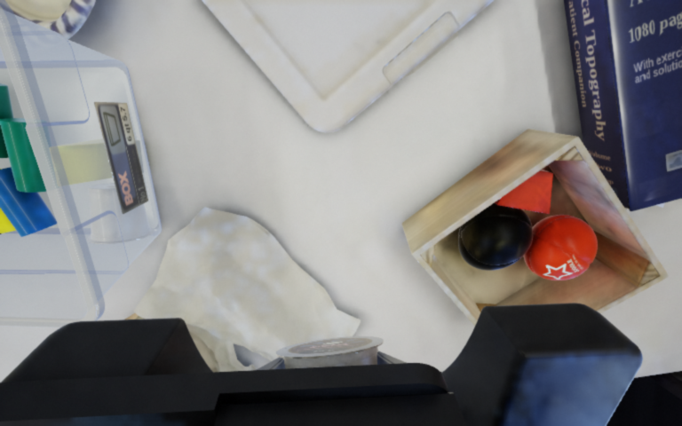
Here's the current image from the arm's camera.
Measure the straight-line distance from the point at (655, 90) to the red juggling ball located at (558, 249).
about 12.0 cm
From the camera's point of view, is the red juggling ball located at (558, 249) more than 20 cm away? True or false?
true
Tell me the distance from the viewpoint to the point at (597, 280).
about 25.5 cm
Seen from the camera, which is farther off, the point at (655, 90) or the point at (536, 123)?
the point at (536, 123)
How far away does the point at (2, 99) sit from the point where this was shot?
about 25.9 cm
